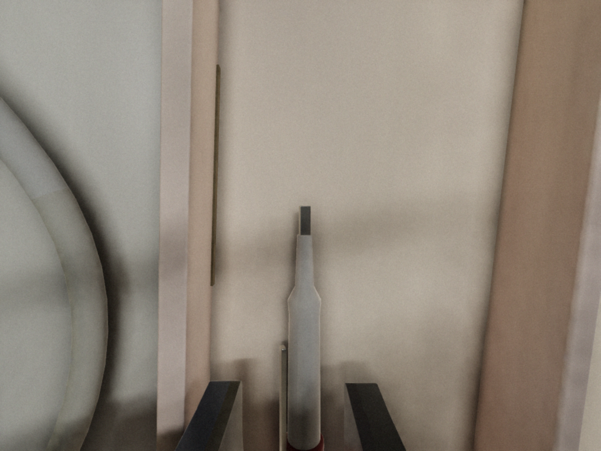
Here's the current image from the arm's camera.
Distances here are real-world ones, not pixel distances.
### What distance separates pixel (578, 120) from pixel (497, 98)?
24 mm.

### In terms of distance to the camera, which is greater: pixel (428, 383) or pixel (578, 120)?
Pixel (428, 383).

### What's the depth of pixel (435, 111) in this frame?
86 mm.

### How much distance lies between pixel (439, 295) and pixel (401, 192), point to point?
32 mm.

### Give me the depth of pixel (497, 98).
85 mm.

